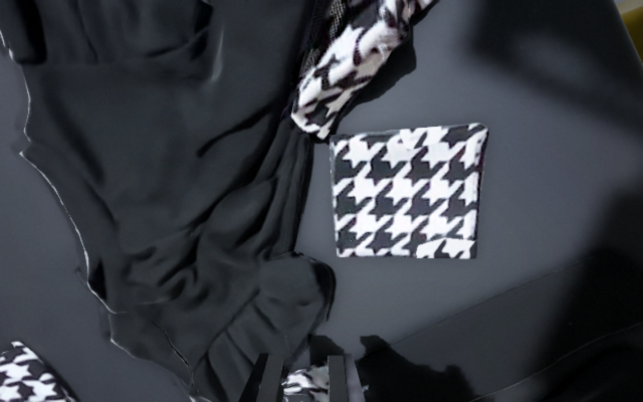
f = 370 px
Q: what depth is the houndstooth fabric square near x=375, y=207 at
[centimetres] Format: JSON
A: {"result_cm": 22.3}
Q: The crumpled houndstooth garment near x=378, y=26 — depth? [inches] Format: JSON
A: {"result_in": 7.1}
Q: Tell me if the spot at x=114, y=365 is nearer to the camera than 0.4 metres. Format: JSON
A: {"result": true}
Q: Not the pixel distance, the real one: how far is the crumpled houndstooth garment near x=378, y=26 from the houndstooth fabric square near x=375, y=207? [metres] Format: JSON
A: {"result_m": 0.099}
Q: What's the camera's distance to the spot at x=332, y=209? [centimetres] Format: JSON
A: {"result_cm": 23.0}
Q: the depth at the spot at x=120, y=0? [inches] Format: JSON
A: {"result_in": 7.8}
